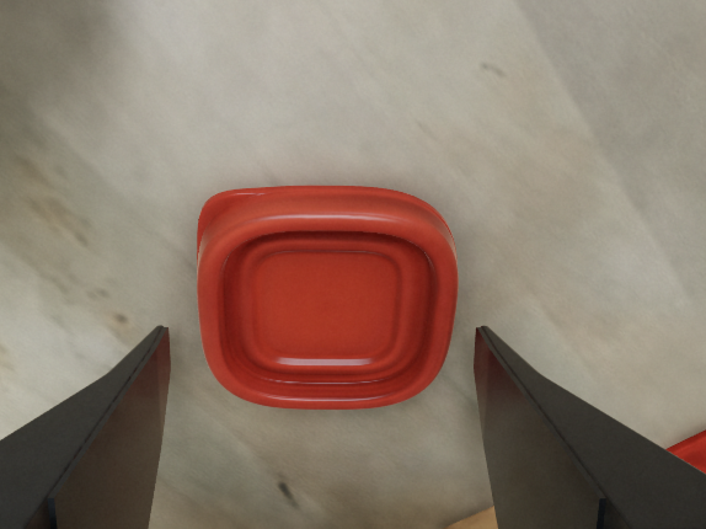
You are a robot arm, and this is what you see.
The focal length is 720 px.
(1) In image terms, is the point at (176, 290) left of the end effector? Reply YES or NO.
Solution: YES.
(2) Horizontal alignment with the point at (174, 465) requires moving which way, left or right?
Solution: Left.
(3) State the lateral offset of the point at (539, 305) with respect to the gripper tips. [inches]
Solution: Right: 2.3 inches.
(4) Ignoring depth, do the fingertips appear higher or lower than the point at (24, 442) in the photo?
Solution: Higher.
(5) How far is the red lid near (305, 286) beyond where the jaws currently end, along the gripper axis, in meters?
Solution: About 0.013 meters.
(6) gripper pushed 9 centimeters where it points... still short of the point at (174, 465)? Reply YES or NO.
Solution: NO.
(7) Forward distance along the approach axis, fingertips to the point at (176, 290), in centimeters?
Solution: About 2.0 centimeters.
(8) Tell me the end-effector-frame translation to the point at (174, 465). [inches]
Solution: Left: 1.9 inches, down: 2.3 inches and forward: 1.7 inches.
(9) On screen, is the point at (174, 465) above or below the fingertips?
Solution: Below.
